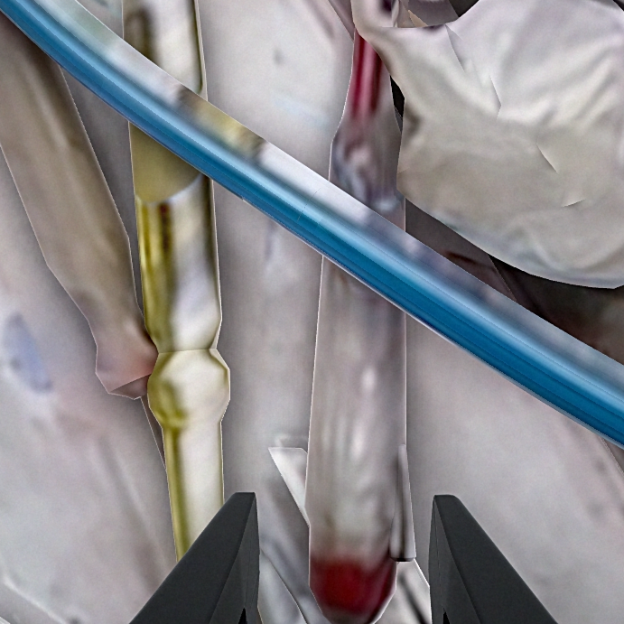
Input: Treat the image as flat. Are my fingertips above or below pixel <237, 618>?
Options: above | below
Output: above
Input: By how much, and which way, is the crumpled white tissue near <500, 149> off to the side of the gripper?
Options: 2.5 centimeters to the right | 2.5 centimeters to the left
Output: 2.5 centimeters to the right
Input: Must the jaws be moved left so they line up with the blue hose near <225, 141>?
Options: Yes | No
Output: Yes
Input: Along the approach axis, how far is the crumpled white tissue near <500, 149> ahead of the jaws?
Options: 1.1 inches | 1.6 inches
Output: 1.6 inches
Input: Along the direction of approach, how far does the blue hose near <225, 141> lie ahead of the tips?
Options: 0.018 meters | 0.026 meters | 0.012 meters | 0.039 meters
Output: 0.039 meters
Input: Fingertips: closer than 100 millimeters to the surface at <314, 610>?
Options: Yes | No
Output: Yes
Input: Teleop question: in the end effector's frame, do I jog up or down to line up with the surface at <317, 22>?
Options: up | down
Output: up
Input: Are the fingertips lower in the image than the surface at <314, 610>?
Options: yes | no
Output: no
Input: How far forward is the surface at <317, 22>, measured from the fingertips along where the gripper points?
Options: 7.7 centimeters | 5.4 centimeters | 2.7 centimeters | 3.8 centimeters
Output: 7.7 centimeters
